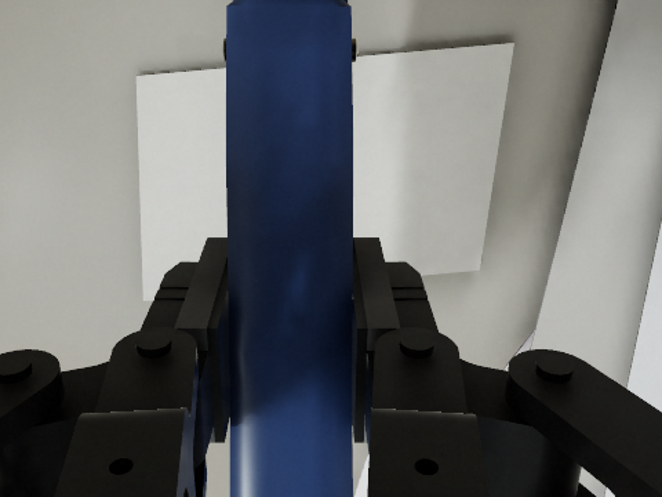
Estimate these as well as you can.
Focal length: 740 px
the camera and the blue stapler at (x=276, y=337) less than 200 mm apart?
Yes
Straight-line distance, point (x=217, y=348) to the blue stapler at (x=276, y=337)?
Approx. 12 mm
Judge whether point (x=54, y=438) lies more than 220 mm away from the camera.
No
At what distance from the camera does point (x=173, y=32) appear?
Approx. 197 mm
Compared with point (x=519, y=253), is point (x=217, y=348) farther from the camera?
No
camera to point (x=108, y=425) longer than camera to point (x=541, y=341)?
No
